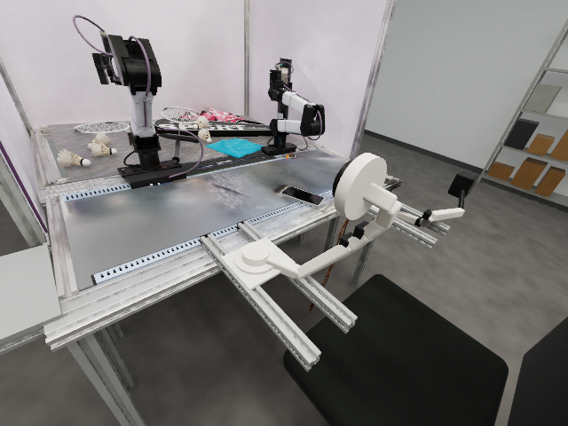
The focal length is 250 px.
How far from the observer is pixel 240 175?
1.040 m

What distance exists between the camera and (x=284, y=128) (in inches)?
46.95

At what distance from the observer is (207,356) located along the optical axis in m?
1.170

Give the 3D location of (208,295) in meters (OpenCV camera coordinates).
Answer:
(-0.418, 0.470, 1.445)

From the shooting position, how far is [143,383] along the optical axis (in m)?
1.069

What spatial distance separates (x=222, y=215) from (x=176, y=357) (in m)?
0.796

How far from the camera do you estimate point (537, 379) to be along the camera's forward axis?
1.711ft

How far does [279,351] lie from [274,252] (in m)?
0.824

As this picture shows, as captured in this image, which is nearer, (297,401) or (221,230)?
(221,230)

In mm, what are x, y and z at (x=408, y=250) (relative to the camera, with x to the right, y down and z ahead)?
(1014, 306, 1919)

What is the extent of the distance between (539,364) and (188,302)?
1423 mm

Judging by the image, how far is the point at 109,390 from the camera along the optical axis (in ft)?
2.086

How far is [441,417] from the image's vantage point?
0.563m

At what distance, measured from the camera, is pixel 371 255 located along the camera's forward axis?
184.0cm

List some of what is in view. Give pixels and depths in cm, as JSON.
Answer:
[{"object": "teal cloth", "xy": [240, 149], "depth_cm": 127.1}, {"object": "white shuttlecock", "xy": [73, 157], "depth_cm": 99.3}, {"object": "phone", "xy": [311, 199], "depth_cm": 90.6}]

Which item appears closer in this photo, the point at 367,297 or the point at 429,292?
the point at 367,297

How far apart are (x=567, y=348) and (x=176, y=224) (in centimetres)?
98.1

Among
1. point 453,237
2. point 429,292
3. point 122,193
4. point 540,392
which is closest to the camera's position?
point 540,392
